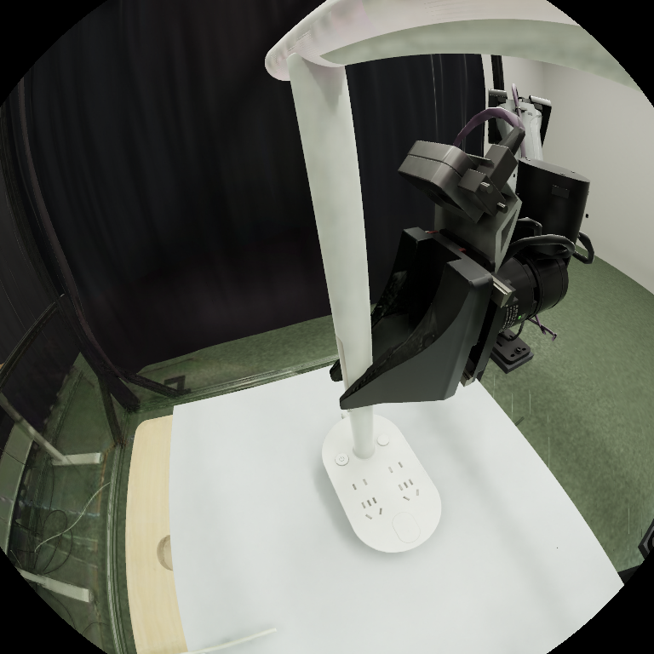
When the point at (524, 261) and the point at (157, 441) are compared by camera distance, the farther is the point at (157, 441).
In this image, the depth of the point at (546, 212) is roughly 0.125 metres.
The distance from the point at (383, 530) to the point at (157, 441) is 0.374 metres.
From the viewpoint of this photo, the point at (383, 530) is 0.213 metres away.
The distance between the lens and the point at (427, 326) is 0.145 metres.
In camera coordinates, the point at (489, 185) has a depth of 0.090 metres.
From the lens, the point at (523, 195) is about 0.136 metres away.
